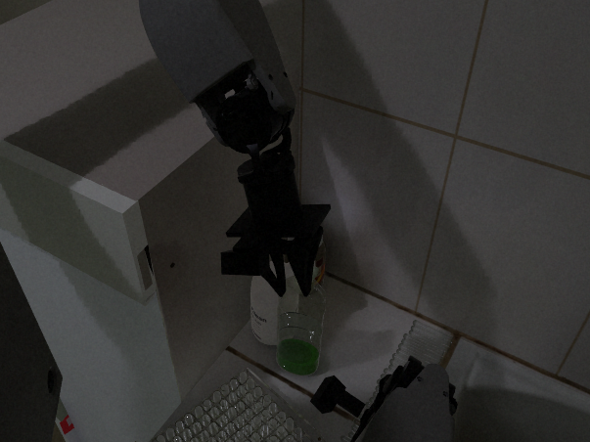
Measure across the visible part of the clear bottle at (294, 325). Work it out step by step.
True size ≈ 7.3 cm
Opposite edges: (276, 324), (322, 327)
Apparent size = sqrt((322 - 276)^2 + (327 - 324)^2) = 46 px
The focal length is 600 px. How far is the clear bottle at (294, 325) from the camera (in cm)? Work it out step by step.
Distance from the camera = focal length * true size / apparent size = 600 * 7.3 / 46 = 95.2 cm
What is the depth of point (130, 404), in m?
1.137
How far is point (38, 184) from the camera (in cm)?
74.5
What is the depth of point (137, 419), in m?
1.168
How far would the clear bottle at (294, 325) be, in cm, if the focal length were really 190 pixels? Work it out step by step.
Distance from the camera = focal length * true size / apparent size = 190 * 7.3 / 46 = 30.2 cm
